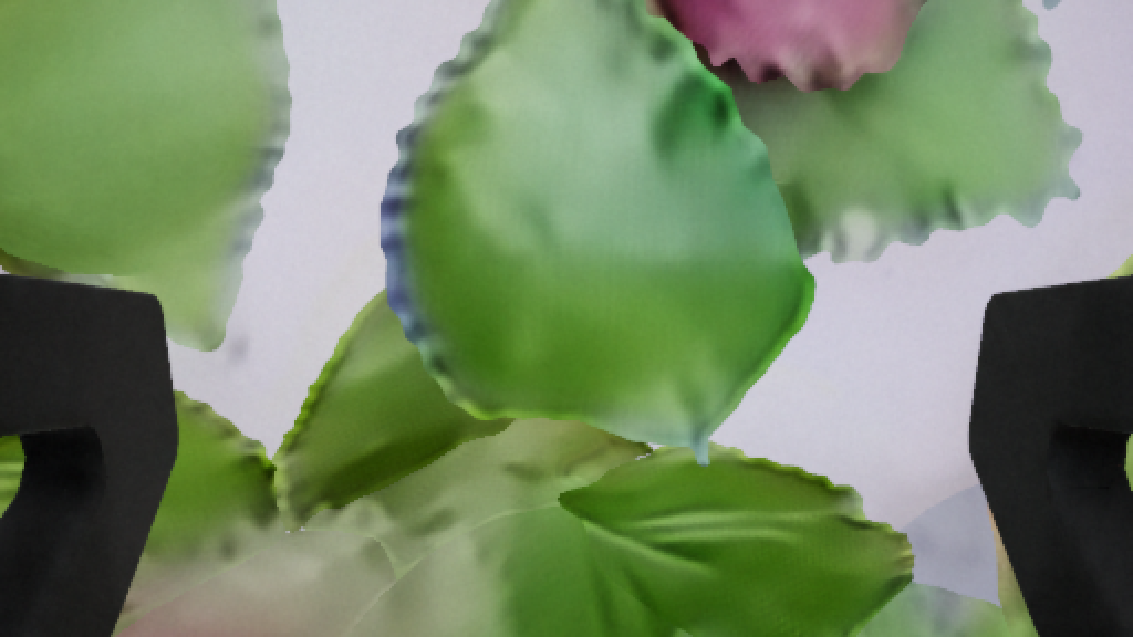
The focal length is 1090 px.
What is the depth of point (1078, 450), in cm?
7.9
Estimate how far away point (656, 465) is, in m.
0.182
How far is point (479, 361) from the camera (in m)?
0.154
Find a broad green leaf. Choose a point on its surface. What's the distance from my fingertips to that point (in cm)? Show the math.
Where the fingertips would meet: at (573, 371), depth ≈ 9.3 cm
Broad green leaf: at (667, 220), depth ≈ 15.5 cm
Ahead = object depth - fingertip depth = 15.5 - 9.3 = 6.2 cm
Right of the fingertips ≈ 1.4 cm
Down from the fingertips ≈ -1.8 cm
Straight-line distance = sqrt(ahead^2 + right^2 + down^2) = sqrt(6.2^2 + 1.4^2 + (-1.8)^2) = 6.6 cm
